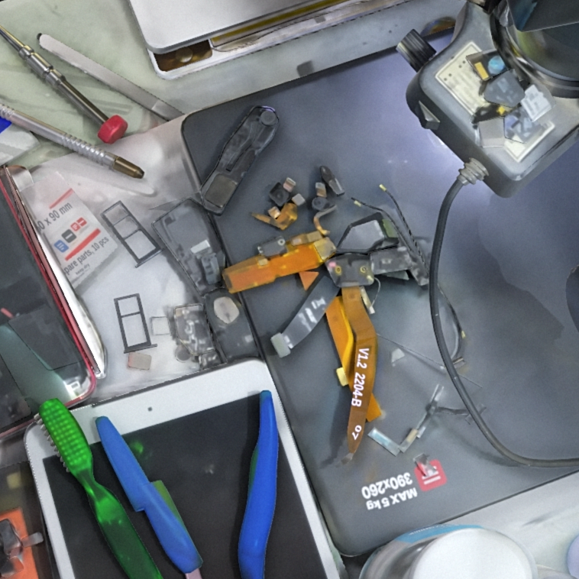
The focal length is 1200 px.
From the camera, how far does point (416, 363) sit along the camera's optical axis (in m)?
0.66

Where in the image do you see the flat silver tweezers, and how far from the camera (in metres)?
(91, 69), 0.722 metres

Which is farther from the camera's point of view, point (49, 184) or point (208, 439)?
point (49, 184)

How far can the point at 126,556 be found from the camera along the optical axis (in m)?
0.61

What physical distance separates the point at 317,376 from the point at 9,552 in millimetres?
187

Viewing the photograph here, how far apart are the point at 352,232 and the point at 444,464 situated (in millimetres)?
136

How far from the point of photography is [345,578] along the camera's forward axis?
0.63 m

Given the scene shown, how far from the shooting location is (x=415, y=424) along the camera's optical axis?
0.65 metres

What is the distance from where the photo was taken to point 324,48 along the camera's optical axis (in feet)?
2.42

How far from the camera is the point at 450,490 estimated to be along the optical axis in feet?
2.09

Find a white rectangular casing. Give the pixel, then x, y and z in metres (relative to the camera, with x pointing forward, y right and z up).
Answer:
(166, 69), at (0.721, -0.074, 0.132)

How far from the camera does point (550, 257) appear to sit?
67.5 centimetres

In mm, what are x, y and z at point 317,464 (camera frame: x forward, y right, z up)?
(638, 15, -94)

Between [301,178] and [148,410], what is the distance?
15.7 cm

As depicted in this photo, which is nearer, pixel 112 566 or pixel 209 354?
pixel 112 566

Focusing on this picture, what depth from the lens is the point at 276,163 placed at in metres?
0.68

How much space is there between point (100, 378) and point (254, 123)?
0.17m

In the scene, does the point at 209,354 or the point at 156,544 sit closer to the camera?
the point at 156,544

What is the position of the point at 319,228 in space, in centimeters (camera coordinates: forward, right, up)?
(66.6, 1.7, 3.4)

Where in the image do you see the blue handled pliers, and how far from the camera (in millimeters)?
[140,490], 620 millimeters
